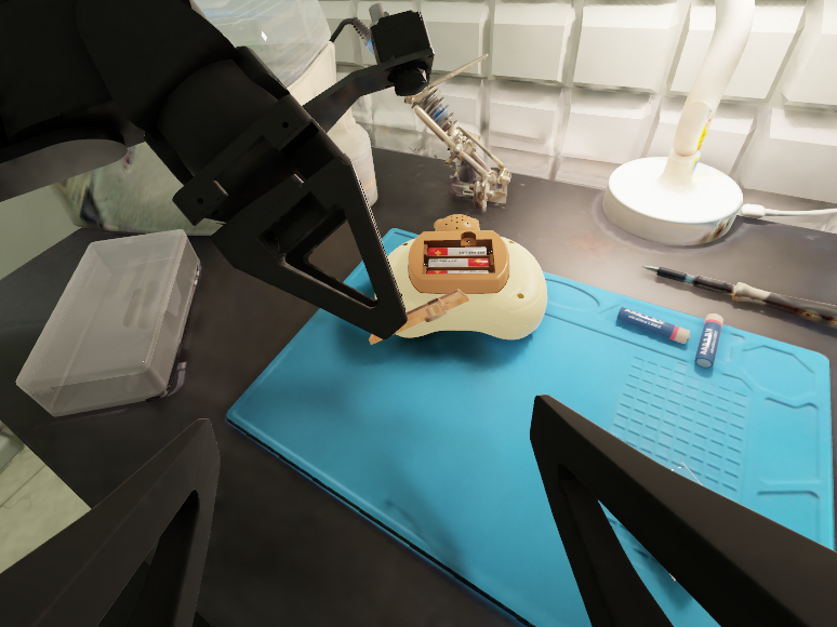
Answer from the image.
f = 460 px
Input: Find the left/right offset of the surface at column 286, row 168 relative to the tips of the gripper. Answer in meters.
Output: Just about 0.036 meters to the left.
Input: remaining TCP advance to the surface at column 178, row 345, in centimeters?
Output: 22.8 centimeters in the pointing direction.
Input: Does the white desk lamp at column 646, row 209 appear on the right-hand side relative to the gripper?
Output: yep
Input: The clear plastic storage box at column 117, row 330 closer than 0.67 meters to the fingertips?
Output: yep
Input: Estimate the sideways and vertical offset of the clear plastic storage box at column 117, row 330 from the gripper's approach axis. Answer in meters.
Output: To line the gripper up with the clear plastic storage box at column 117, row 330 in its own frame, it should move 0.176 meters to the left and 0.112 meters down.
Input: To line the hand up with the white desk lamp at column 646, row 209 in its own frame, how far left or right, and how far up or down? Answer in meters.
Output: It's 0.242 meters to the right and 0.046 meters down in the gripper's frame.
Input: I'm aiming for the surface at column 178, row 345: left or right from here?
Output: The surface at column 178, row 345? left.
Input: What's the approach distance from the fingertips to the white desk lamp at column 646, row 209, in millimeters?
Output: Roughly 269 millimeters.
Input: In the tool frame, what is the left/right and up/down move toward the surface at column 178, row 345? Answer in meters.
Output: The alignment correction needed for the surface at column 178, row 345 in gripper coordinates is 0.143 meters to the left and 0.141 meters down.
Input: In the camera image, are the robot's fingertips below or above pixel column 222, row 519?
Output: In the camera image, the robot's fingertips are above pixel column 222, row 519.
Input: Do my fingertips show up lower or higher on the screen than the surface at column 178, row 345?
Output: In the photo, the fingertips appear lower than the surface at column 178, row 345.
